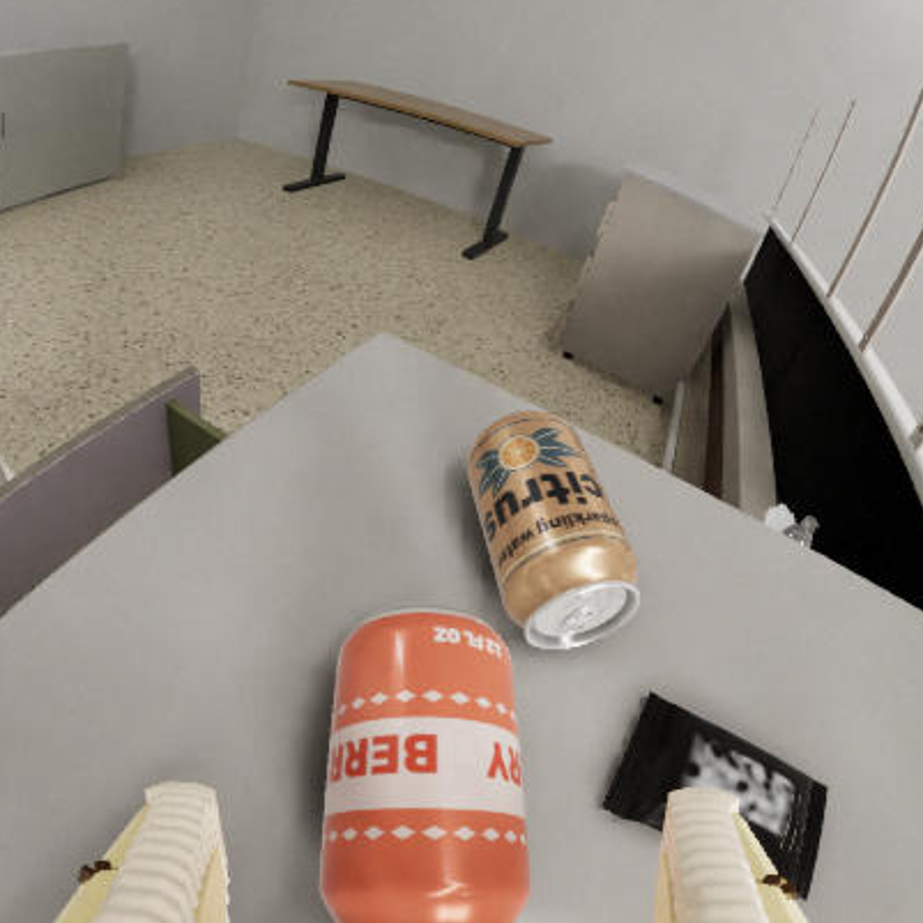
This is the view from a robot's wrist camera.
[request] Straight-line distance, gripper fingertips to the orange can at <546, 567>? Reply in plain English.
[reply] Distance is 5.0 in.
[request] Given the gripper's current pointing direction, how far ahead of the fingertips is the red drink can at <413, 868>? Reply in plain English.
[reply] Approximately 0.3 in.
[request] Required end-effector translation to the spot at <130, 792>? Reply in plain English.
[reply] Shift 4.6 in to the left, 1.5 in down and 1.8 in forward.
